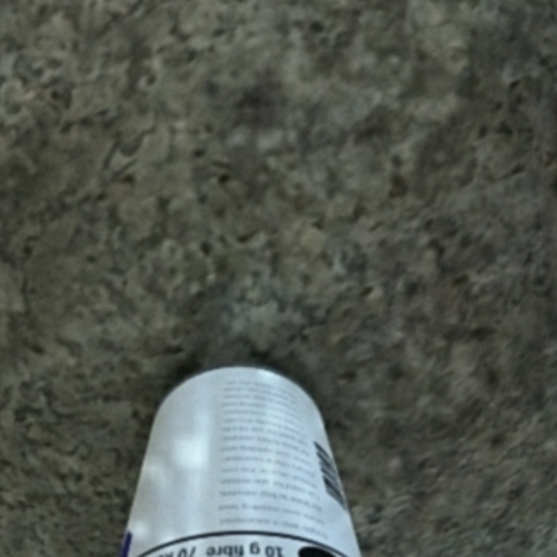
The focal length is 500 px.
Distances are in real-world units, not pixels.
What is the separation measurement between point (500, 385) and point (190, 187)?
0.171 metres

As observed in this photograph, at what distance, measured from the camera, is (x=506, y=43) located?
18.2 centimetres

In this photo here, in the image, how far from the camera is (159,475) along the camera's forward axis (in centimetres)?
14.1

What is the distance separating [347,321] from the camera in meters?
0.211

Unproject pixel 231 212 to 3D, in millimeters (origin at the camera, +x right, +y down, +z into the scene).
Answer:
(-18, -26, 196)

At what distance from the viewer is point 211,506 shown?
118 mm

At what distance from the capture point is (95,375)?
21.2cm

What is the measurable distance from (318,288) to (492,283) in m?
0.079

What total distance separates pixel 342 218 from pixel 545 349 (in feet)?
0.405

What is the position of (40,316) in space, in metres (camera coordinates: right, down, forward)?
(-0.105, 0.017, 0.203)

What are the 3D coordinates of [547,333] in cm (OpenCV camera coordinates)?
(13.1, 2.7, 21.9)

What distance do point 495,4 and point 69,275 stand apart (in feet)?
0.709

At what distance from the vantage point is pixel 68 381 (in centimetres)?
21.2

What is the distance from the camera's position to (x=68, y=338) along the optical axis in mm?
207

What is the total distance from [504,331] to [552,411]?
0.062 m

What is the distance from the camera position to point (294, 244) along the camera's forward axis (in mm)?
201

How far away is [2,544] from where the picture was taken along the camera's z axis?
24.1 cm

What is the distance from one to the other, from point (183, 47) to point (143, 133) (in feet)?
0.123
